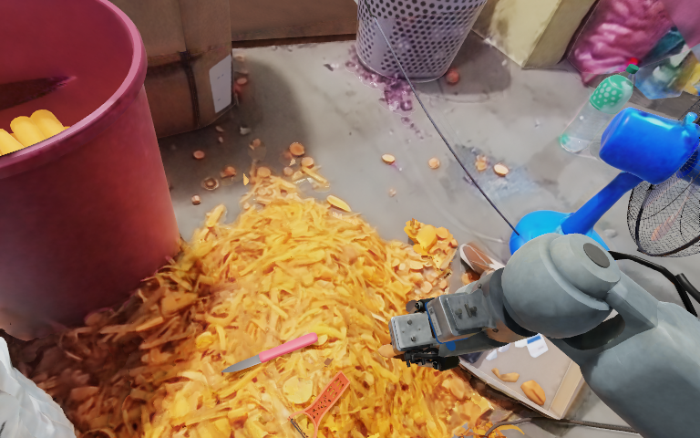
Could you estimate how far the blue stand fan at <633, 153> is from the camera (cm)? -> About 84 centimeters.
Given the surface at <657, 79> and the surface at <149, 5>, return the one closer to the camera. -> The nearer one is the surface at <149, 5>.
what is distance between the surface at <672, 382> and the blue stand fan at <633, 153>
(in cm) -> Around 66 centimeters.
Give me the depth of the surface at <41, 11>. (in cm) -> I'd say 69 centimeters.
